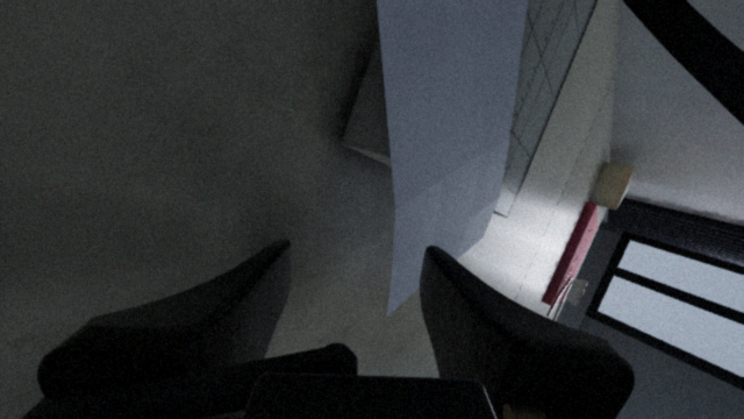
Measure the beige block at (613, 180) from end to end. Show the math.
True size ≈ 12.8 cm
Opposite edges: (604, 207), (619, 165)
Size in the image = sqrt((619 - 604)^2 + (207 - 165)^2) = 45 px
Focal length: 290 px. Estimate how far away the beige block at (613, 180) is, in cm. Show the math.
Distance = focal length * true size / size in the image = 290 * 12.8 / 45 = 82.5 cm
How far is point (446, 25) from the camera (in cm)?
10.9
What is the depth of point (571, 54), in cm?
23.0
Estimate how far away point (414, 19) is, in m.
0.097
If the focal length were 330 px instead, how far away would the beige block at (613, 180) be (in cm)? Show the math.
Distance = focal length * true size / size in the image = 330 * 12.8 / 45 = 93.9 cm
